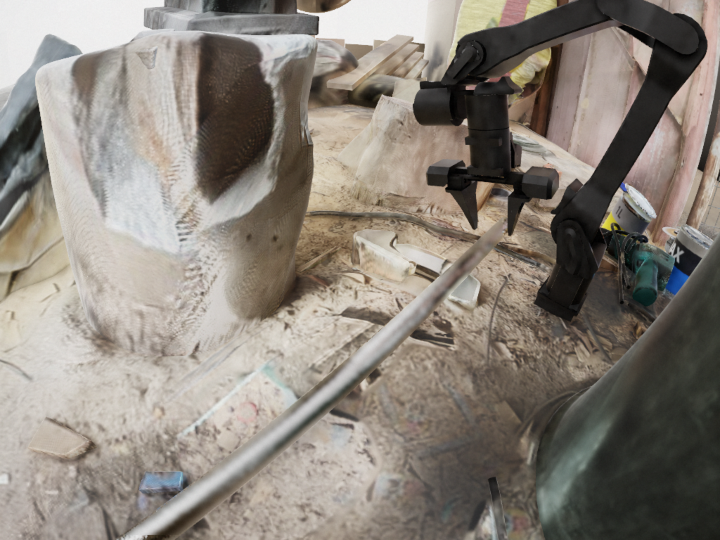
- Looking at this photo, what's the depth of the long metal strip at (354, 373)?
a. 442 mm
b. 299 mm
c. 653 mm
- b.
- am i right that point (322, 259) is further from camera than the blue scrap at (172, 484)
a. No
b. Yes
- b.
- Measure the straight-line distance from the long metal strip at (354, 373) to the blue scrap at (172, 484).
a. 181 mm
b. 87 mm
- a.
- Could you estimate how far point (463, 301) is from the camera?
a. 125 mm
b. 432 mm
c. 233 mm
- b.
- Determine the distance from point (200, 102) to the green power drill at (657, 270).
a. 390 mm
b. 703 mm
- b.
- From this vantage point, how far off is point (209, 313)?
a. 183 mm
b. 570 mm
c. 323 mm
d. 104 mm
- c.
